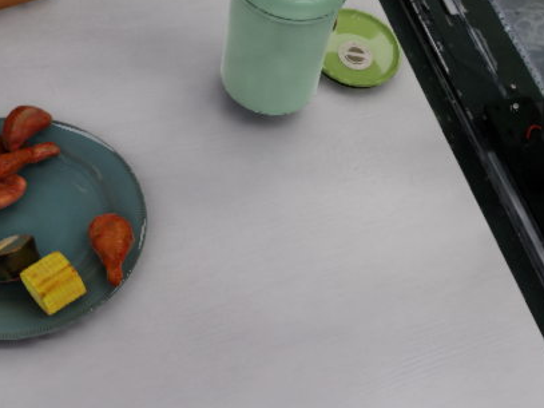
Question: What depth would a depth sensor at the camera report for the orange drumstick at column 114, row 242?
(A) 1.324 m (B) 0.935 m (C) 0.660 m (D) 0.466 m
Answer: (C)

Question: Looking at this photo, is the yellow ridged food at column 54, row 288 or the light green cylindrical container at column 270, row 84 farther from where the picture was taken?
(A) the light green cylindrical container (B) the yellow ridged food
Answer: (A)

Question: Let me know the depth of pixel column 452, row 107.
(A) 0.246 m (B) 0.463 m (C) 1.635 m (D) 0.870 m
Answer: (D)

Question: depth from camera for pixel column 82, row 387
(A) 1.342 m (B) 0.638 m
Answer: (B)

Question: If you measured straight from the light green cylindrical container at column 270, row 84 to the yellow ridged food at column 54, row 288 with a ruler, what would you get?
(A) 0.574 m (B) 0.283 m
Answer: (B)

